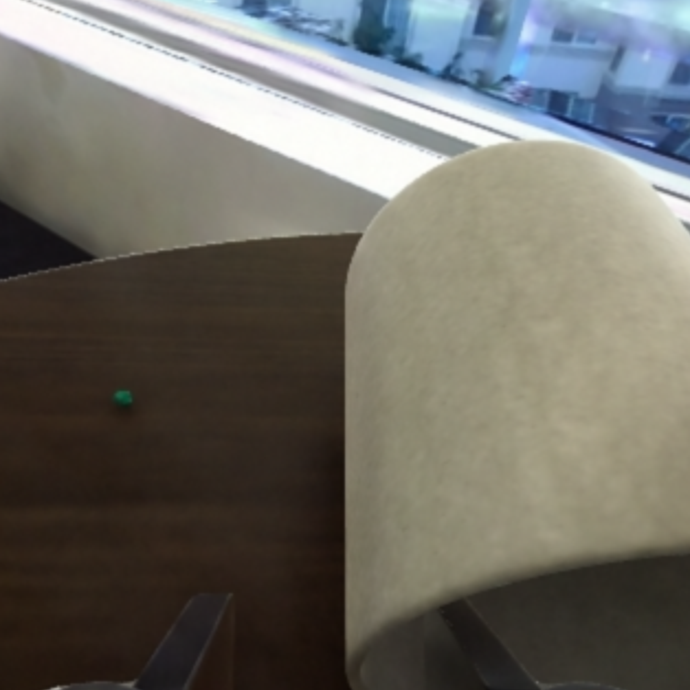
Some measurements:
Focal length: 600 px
> I'm trying to figure out if point 176,528 or point 128,332 is closer to the camera. Which?
A: point 176,528
B: point 128,332
A: point 176,528
> Which is more close to camera, point 581,482 or point 425,357?
A: point 425,357
B: point 581,482
B: point 581,482
> Between point 528,212 and point 293,572, which is at greater depth?
A: point 293,572
B: point 528,212
A: point 293,572
> Estimate the distance between the camera and point 398,655.
A: 7cm
B: 17cm
C: 11cm
C: 11cm
